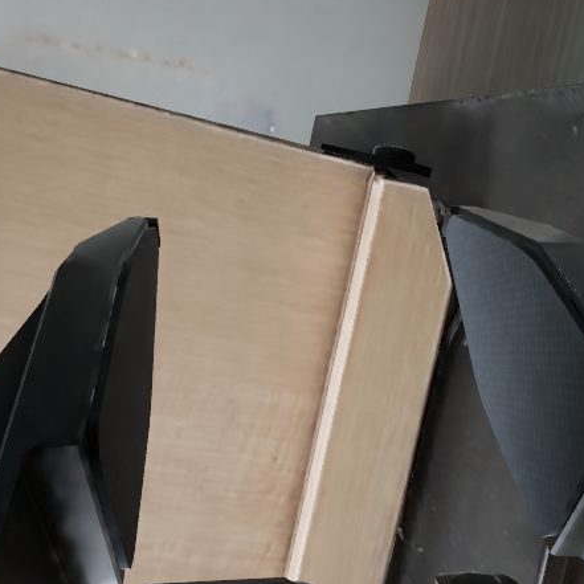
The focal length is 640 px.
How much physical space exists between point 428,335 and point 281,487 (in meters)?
0.076

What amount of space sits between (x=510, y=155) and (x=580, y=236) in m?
0.042

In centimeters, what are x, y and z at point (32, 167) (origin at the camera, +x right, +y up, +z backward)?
(-8.1, 3.9, -19.8)

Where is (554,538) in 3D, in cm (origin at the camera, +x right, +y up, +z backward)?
(3.1, -2.9, -7.8)

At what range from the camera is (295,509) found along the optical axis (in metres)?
0.235

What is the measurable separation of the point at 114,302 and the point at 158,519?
17.1 cm

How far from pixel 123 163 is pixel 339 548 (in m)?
0.152

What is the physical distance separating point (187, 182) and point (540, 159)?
11.7cm

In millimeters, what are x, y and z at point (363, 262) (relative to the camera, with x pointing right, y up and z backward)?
(24, 10, -217)

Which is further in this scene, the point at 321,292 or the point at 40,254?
the point at 321,292

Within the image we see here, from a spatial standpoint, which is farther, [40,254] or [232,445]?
[232,445]

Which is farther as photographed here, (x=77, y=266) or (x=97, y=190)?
(x=97, y=190)

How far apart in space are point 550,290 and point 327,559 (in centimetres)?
18.0

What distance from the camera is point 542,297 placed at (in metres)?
0.077

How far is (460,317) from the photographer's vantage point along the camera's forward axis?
0.228 meters

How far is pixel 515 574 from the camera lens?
0.198 metres

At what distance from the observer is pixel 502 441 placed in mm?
89

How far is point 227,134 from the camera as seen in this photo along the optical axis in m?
0.212

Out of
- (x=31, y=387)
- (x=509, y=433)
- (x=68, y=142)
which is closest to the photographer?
(x=31, y=387)

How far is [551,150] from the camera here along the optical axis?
0.682 ft

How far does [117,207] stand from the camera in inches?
8.10

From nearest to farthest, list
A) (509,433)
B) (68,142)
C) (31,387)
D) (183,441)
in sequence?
(31,387), (509,433), (68,142), (183,441)

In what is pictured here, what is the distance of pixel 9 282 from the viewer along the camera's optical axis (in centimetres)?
20.0
